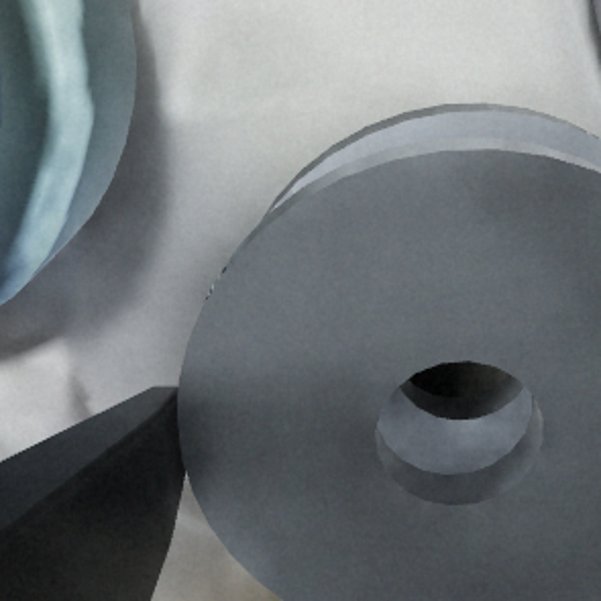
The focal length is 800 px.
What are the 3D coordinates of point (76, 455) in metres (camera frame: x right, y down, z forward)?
(-0.023, 0.016, 0.082)

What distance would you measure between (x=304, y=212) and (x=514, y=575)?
0.196 ft

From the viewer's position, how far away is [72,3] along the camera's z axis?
8.5cm

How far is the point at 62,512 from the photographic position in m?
0.073

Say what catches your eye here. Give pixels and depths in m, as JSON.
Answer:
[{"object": "thick grey metal cylinder", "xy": [331, 257], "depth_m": 0.095}]

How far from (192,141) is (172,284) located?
0.023m

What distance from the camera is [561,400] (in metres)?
0.100

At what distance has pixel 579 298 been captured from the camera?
0.095 m

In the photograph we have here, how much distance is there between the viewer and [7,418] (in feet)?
0.464

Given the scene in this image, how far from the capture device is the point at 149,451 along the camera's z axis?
93 millimetres

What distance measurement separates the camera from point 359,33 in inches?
4.49

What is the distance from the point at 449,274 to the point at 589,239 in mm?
17

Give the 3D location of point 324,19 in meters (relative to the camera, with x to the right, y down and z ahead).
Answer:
(0.003, -0.039, 0.114)

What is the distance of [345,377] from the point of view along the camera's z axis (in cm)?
10.1

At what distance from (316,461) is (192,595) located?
0.064 metres
